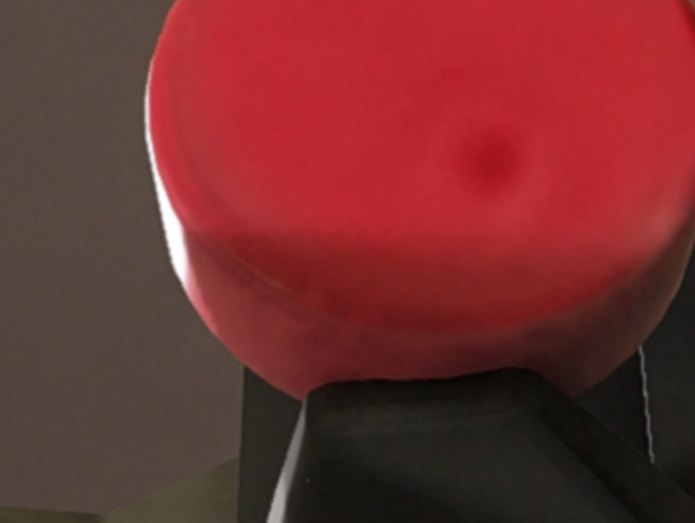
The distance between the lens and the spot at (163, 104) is 93 millimetres.
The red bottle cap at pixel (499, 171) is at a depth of 90 millimetres.
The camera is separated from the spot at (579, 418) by 92 millimetres.
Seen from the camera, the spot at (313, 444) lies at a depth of 91 millimetres.
